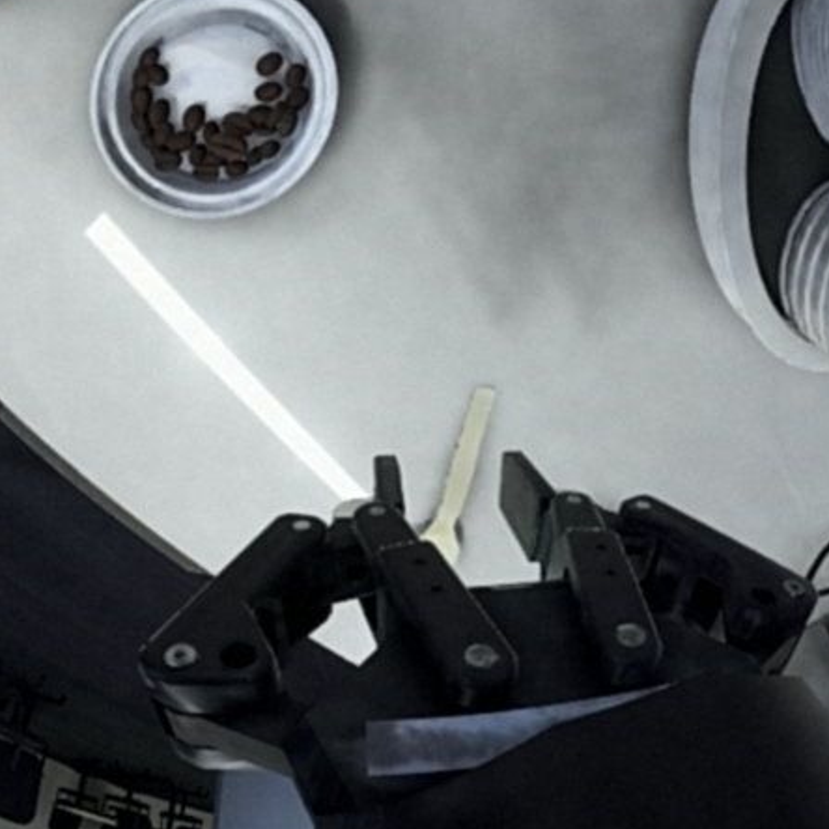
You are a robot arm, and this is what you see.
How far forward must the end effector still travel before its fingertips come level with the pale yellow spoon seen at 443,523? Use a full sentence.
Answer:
The forward offset of the pale yellow spoon seen at 443,523 from the gripper's fingertips along the approach axis is 4.2 inches.
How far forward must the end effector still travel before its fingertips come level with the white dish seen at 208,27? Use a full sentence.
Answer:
The forward offset of the white dish seen at 208,27 from the gripper's fingertips along the approach axis is 1.1 inches.
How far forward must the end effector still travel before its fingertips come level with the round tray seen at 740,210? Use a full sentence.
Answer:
The forward offset of the round tray seen at 740,210 from the gripper's fingertips along the approach axis is 0.4 inches.
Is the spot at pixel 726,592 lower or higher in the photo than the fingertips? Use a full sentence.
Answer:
The spot at pixel 726,592 is lower in the photo.
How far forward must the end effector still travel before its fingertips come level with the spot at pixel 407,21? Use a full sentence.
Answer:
The forward offset of the spot at pixel 407,21 from the gripper's fingertips along the approach axis is 1.2 inches.
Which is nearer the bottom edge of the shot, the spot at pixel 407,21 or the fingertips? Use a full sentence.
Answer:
The fingertips are nearer the bottom of the shot than the spot at pixel 407,21.
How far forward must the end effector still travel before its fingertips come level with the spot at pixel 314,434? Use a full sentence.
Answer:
The forward offset of the spot at pixel 314,434 from the gripper's fingertips along the approach axis is 3.7 inches.
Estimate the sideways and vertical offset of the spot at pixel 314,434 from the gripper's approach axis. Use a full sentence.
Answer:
The alignment correction needed for the spot at pixel 314,434 in gripper coordinates is 2.1 inches left and 0.7 inches down.
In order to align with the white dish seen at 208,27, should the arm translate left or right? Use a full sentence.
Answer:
In the photo, the white dish seen at 208,27 is found to the left of the gripper.
